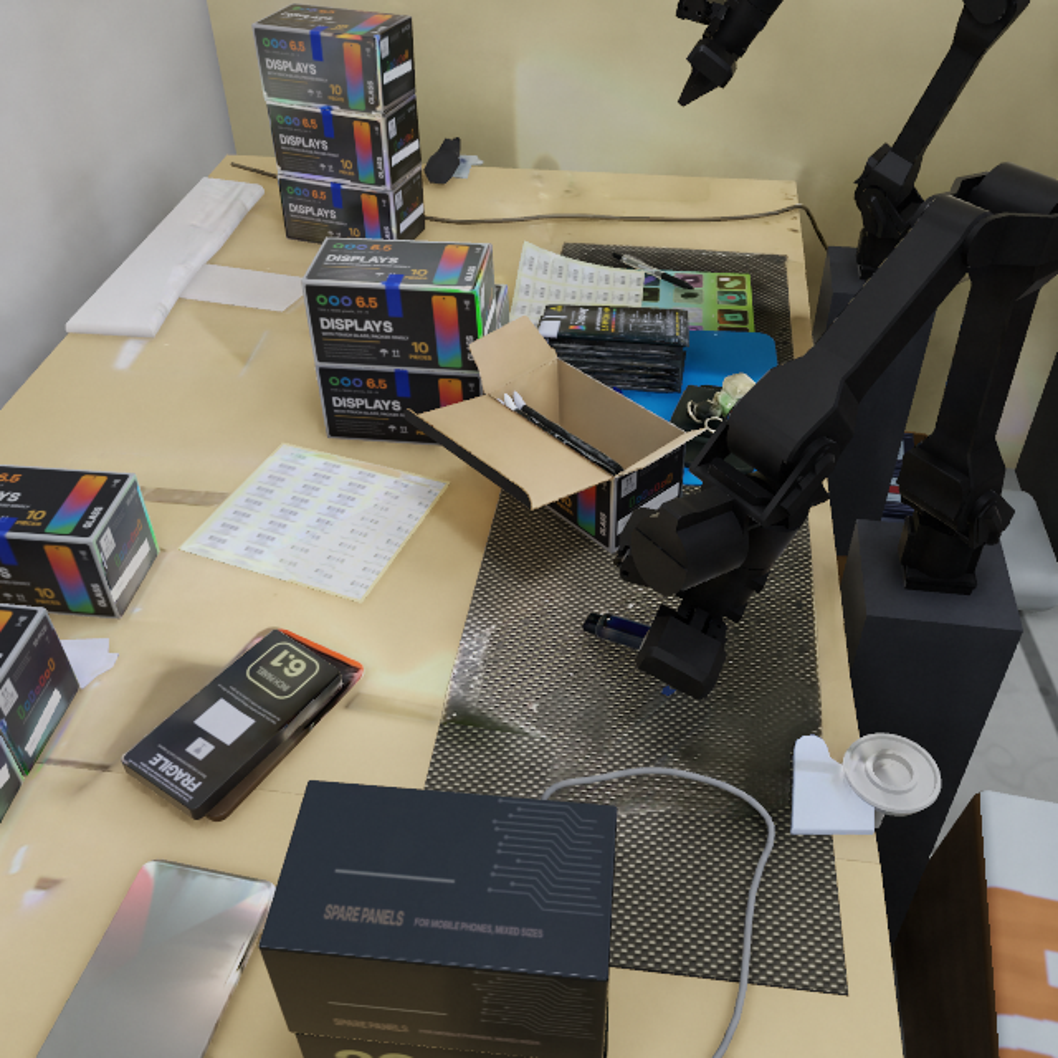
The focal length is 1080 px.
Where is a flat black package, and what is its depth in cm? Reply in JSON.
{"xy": [275, 706], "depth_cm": 90.3}
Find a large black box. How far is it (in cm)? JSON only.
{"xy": [470, 911], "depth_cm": 57.1}
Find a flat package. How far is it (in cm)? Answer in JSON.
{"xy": [352, 676], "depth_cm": 94.8}
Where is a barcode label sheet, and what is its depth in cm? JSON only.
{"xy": [298, 523], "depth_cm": 111.6}
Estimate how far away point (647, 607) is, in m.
1.018
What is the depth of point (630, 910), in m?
0.785
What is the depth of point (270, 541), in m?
1.096
